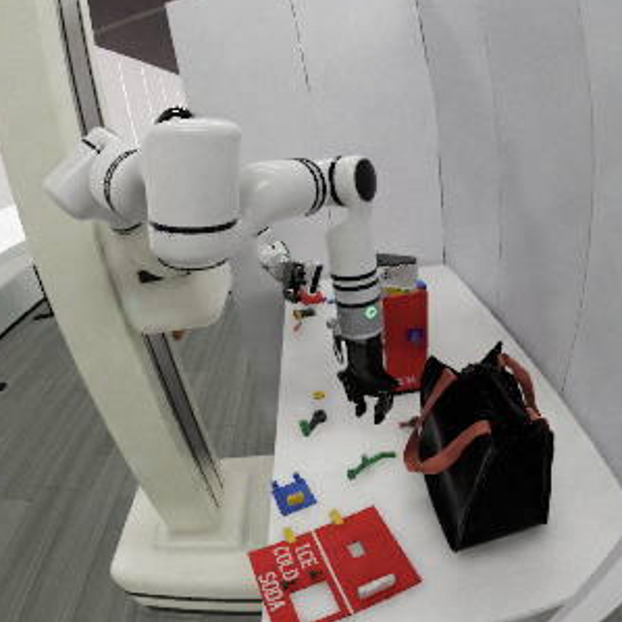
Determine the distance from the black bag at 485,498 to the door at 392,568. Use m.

approx. 0.16 m

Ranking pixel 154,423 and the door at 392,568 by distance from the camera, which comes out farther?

pixel 154,423

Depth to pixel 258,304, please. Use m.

approx. 1.51 m

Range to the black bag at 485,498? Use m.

approx. 0.45 m

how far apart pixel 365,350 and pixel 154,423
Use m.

approx. 0.51 m

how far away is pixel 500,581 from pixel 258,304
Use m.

approx. 1.25 m

